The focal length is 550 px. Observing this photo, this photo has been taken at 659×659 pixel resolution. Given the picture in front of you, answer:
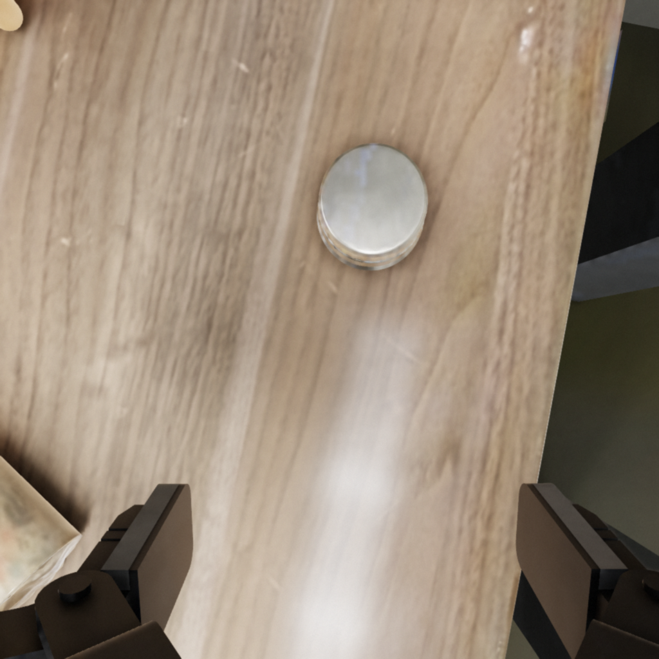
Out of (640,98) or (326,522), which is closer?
(326,522)

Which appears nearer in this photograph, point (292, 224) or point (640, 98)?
point (292, 224)

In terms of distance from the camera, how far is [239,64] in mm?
207

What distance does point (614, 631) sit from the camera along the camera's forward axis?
0.248 ft

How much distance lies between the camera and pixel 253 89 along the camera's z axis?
0.679 ft

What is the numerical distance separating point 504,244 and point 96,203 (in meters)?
0.152

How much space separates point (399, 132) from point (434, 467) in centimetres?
12.4

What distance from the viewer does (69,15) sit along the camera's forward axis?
8.20 inches

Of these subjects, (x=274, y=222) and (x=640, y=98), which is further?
(x=640, y=98)

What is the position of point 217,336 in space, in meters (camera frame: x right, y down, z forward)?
(-0.041, 0.002, 0.204)

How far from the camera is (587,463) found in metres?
1.064

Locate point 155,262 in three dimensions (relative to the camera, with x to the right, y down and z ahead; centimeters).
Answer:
(-6.4, -2.5, 20.5)

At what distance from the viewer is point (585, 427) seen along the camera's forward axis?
106.6 cm

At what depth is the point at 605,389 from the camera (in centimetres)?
106.9

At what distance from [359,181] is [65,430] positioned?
5.49 inches

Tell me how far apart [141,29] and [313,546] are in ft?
0.663

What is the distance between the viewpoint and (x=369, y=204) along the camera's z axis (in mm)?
193

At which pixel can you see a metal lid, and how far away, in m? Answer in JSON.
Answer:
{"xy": [377, 194], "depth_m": 0.193}
